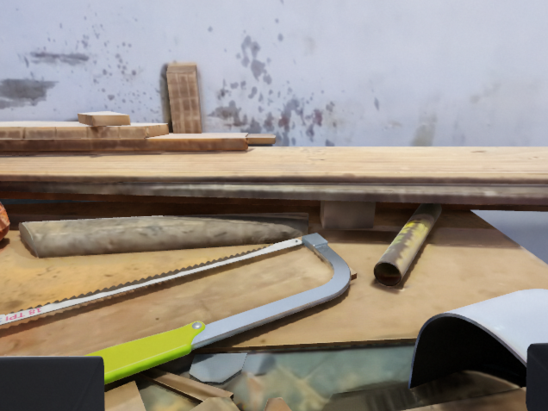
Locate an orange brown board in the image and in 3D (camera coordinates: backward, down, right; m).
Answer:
(171, 142), at (-0.480, -0.078, -0.128)

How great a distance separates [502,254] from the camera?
412mm

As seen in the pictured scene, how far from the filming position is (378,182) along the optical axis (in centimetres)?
42.5

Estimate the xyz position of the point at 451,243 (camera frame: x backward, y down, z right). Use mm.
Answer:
(-435, 43, 197)

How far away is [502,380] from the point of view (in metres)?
0.26

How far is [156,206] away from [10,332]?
0.889 ft

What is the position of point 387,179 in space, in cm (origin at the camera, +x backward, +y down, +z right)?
(-42.4, -2.7, 12.2)

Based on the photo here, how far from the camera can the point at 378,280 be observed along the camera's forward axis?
0.36 meters

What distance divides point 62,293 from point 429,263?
355mm

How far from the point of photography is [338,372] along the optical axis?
0.27m

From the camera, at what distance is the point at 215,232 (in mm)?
425

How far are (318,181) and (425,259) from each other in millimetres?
137

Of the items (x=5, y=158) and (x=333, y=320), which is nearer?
(x=333, y=320)

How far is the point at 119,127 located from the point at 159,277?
224 mm

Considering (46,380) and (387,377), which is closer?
(46,380)

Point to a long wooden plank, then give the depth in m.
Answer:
[343,192], 0.417 m

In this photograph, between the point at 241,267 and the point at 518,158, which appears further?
the point at 518,158

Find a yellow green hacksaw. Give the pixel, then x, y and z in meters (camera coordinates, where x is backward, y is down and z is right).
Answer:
(150,350), at (-0.256, 0.098, -0.084)

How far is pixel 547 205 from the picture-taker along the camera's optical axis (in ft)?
1.33

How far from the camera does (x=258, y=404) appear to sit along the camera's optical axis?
24.2 centimetres
